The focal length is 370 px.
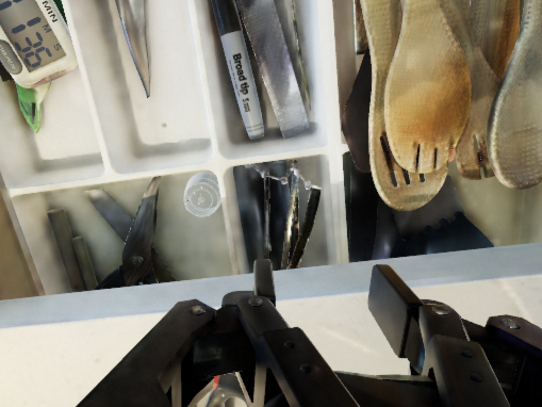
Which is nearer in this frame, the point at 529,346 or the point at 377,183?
the point at 529,346

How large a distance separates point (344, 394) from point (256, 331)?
1.28 inches

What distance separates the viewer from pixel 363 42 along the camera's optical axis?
31.4 centimetres

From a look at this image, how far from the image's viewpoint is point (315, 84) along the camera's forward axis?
0.321 m

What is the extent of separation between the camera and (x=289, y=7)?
307mm

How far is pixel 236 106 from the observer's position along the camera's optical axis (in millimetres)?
328

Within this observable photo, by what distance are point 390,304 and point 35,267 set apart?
1.035 ft

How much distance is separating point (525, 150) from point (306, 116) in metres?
0.165

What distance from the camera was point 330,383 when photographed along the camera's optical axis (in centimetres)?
8.0

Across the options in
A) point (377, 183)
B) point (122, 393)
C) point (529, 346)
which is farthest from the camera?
point (377, 183)

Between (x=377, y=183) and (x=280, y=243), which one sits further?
(x=280, y=243)

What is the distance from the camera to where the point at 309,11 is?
0.304m

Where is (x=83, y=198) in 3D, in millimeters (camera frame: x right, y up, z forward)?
(-185, 4, 348)

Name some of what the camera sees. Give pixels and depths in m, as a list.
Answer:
- marker pen [253,125]: 0.319 m
- wooden spork [426,118]: 0.270 m
- slotted wooden spoon [381,22]: 0.267 m

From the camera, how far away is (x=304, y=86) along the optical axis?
32.6 cm

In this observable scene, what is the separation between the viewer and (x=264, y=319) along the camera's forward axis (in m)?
0.110

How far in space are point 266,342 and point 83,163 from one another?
1.010 feet

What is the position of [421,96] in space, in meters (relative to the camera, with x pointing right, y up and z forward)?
(0.102, 0.073, 0.266)
